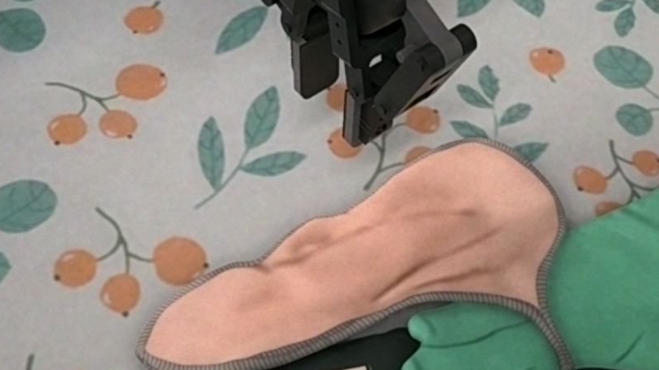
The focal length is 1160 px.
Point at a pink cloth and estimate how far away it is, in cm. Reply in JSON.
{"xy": [482, 178], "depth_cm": 60.2}
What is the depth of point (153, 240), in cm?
57.6
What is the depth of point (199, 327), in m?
0.538
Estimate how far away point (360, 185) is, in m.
0.604
